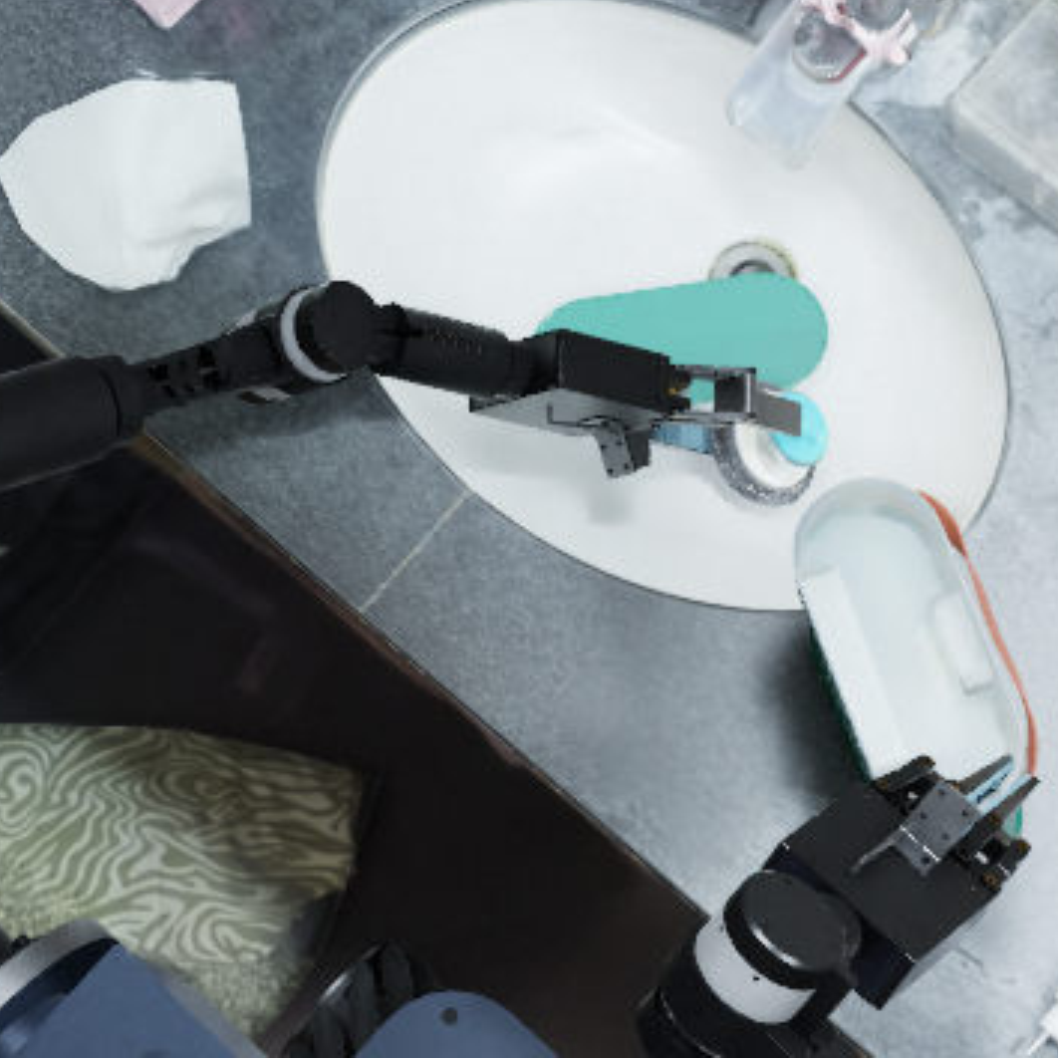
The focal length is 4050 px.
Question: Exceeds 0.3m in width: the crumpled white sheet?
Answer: no

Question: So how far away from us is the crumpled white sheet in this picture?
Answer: around 2.74m

